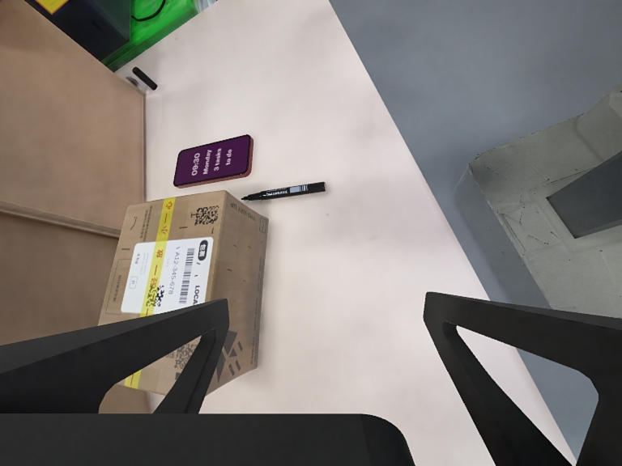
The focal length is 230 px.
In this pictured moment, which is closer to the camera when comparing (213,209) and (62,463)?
(62,463)

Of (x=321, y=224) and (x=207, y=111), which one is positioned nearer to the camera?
(x=321, y=224)

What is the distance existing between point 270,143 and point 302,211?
5.42 inches

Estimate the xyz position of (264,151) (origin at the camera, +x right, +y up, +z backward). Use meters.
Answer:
(-0.076, 0.133, -0.377)

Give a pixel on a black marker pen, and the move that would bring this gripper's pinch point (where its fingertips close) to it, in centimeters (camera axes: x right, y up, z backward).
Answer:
(284, 191), offset (-4.4, 9.3, -22.3)

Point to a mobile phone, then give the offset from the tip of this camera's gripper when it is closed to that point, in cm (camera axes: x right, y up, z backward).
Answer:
(202,159), offset (-19.6, 16.3, -30.0)

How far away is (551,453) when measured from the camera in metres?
0.06

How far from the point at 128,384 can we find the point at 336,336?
0.21 m

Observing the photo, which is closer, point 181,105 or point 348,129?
point 348,129

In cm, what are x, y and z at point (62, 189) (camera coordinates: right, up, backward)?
(-34.5, 6.0, -32.2)

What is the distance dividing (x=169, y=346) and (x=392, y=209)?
27.1cm

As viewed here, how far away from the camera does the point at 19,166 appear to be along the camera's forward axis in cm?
28.7

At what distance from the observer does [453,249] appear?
256 millimetres

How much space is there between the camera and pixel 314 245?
1.013ft

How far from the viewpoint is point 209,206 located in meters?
0.25

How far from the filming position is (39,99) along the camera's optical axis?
0.33 metres

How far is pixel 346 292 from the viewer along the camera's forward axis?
0.921 feet

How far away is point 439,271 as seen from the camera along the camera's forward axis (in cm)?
25.5

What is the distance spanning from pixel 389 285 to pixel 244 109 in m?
0.38
